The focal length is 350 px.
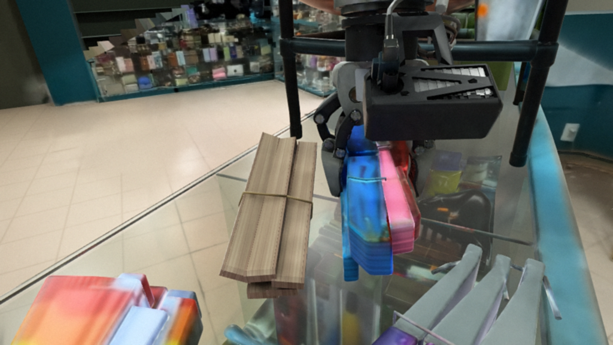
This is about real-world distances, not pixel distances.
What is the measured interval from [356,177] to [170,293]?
0.488ft

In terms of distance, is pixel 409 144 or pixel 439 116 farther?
pixel 409 144

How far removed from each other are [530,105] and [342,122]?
0.24 metres

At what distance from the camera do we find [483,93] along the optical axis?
0.18m

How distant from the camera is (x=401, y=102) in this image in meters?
0.17

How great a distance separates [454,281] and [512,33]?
30.5 cm

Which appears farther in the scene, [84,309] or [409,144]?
[409,144]

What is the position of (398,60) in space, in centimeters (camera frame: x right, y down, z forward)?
(4.6, -5.6, 17.2)

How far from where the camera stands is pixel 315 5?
460mm

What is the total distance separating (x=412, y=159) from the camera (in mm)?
297

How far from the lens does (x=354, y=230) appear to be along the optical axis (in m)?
0.20

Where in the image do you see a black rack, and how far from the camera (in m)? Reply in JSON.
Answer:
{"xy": [464, 50], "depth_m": 0.376}

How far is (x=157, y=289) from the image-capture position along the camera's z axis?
22.5cm

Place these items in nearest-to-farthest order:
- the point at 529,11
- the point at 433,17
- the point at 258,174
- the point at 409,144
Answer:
the point at 433,17 < the point at 409,144 < the point at 258,174 < the point at 529,11

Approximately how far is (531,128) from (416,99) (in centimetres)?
29.2

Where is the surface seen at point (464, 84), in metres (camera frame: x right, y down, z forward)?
(0.080, -0.045, 0.176)

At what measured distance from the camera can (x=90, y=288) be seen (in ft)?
0.58

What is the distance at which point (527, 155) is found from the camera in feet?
1.34
